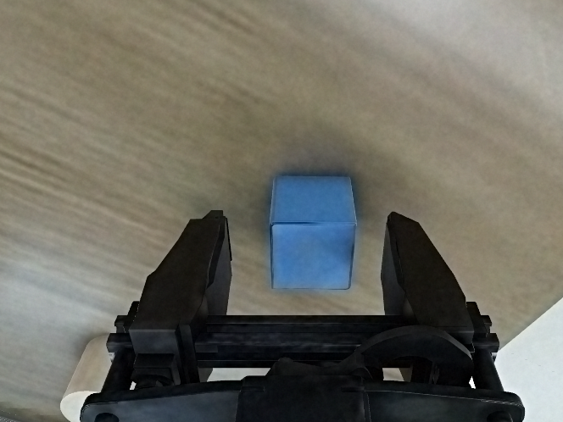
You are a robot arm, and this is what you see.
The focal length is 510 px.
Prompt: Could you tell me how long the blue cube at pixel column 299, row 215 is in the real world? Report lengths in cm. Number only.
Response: 4.0

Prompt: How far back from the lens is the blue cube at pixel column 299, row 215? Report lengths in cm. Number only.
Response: 16.6

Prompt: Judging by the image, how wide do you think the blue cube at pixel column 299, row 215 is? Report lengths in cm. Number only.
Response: 2.8

